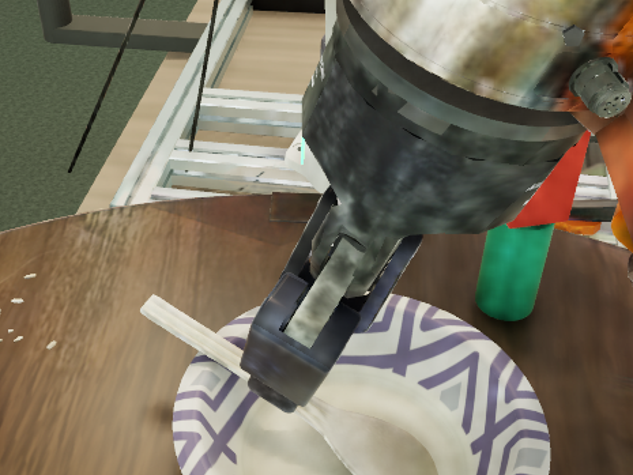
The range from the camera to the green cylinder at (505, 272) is 0.451 m.
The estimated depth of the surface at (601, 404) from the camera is 0.433 m.
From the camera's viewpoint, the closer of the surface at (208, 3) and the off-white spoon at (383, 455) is the off-white spoon at (383, 455).
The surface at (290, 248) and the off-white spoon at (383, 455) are 0.149 m apart.
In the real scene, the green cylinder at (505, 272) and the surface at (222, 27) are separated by 0.812 m, point to point.
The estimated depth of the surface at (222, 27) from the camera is 1.176 m.
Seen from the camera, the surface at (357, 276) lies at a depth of 0.274 m.
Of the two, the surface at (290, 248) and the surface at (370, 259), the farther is the surface at (290, 248).
